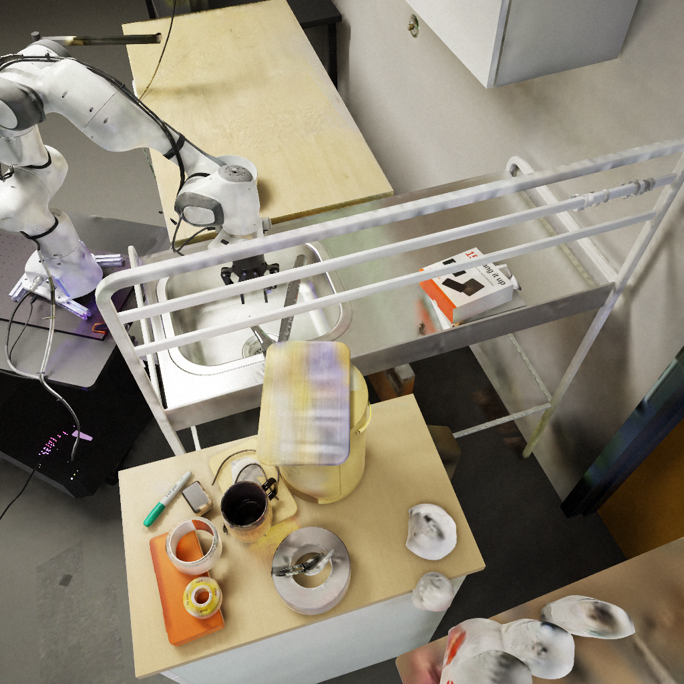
Input: How far away from the viewer does the grey tape roll at (296,538) sit?
Output: 1.13 meters.
Input: depth check: the mug at (252,522) vs the surface at (190,87), which is farther
Output: The surface at (190,87).
Input: the surface at (190,208) or the crumpled bag at (514,642) nearer to camera
Output: The crumpled bag at (514,642).
Input: Can you tell how far the rounded rectangular board at (319,380) is from the camera?
Output: 1.05 meters.
Input: What depth does the camera see the small yellow tape roll at (200,588) at?
Output: 1.08 meters.
Input: Find the distance between the surface at (626,475) and the camera.
Output: 1.87 meters.
